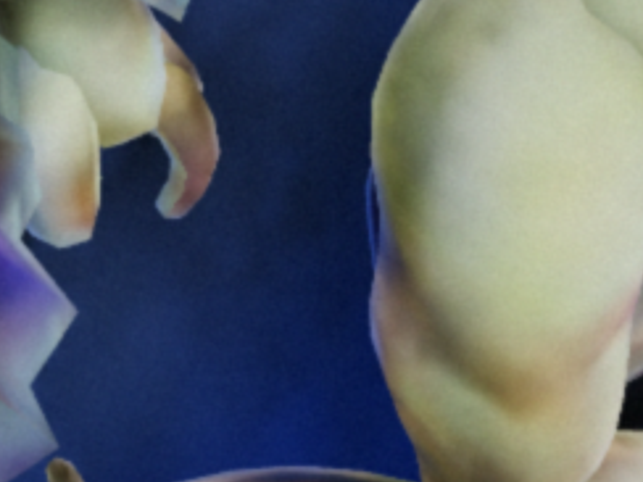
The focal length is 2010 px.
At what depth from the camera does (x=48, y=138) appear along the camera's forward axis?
5.85 inches

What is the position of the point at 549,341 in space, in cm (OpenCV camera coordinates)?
(1.6, 0.7, 14.2)

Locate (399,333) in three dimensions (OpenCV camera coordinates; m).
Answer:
(0.006, 0.007, 0.147)

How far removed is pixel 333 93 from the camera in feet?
0.670

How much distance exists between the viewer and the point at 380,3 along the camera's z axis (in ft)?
0.672

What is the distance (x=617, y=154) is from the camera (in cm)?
13.5

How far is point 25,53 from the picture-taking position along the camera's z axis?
0.148 metres

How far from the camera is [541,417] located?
14.9 centimetres

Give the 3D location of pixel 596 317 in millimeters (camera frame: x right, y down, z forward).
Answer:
(19, 5, 141)

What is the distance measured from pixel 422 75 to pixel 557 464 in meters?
0.036

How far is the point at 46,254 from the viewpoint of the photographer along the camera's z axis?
7.43 inches

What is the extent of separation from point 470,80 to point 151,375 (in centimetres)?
7.5

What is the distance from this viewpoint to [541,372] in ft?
0.474

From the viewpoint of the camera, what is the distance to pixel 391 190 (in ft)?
0.451
